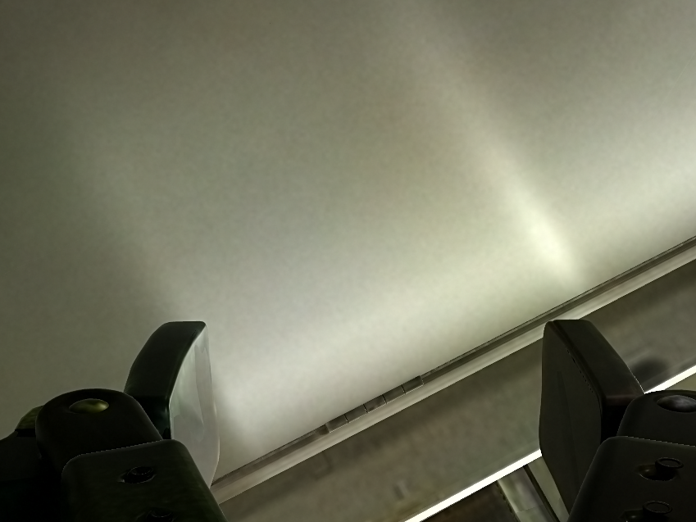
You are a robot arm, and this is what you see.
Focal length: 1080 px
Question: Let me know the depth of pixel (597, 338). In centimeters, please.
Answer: Around 15.2 centimeters.

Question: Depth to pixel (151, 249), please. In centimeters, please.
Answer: Looks like 46.0 centimeters.

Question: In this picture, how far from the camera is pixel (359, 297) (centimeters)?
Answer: Pixel (359, 297) sits about 68.0 centimeters away.

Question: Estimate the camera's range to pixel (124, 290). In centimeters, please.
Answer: 48.5 centimeters from the camera.

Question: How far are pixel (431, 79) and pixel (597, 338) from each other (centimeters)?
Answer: Approximately 30.7 centimeters.

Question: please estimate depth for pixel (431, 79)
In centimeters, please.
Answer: It's roughly 44.7 centimeters from the lens.

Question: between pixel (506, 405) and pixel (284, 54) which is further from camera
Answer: That would be pixel (506, 405).

